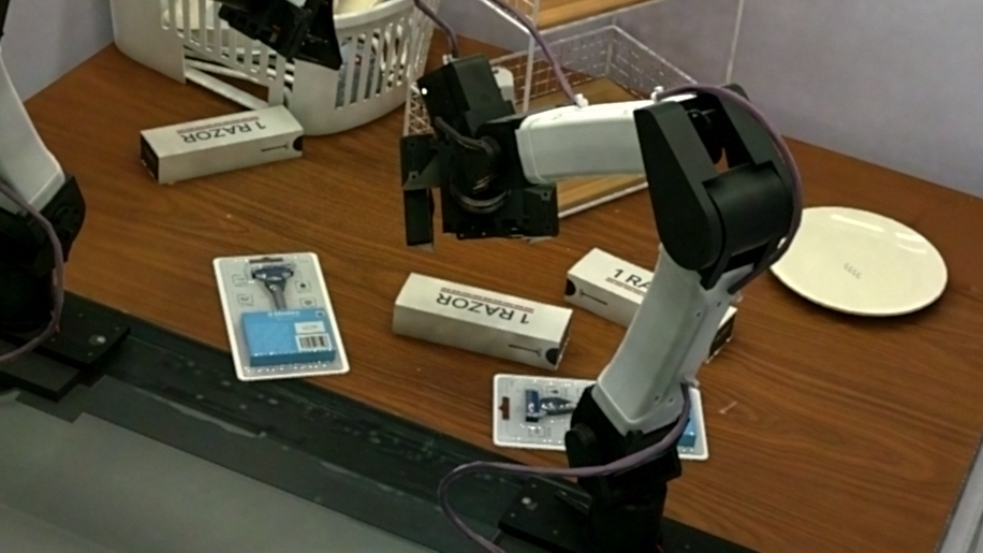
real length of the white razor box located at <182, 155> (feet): 0.6
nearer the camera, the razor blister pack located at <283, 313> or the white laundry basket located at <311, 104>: razor blister pack
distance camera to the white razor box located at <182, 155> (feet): 7.0
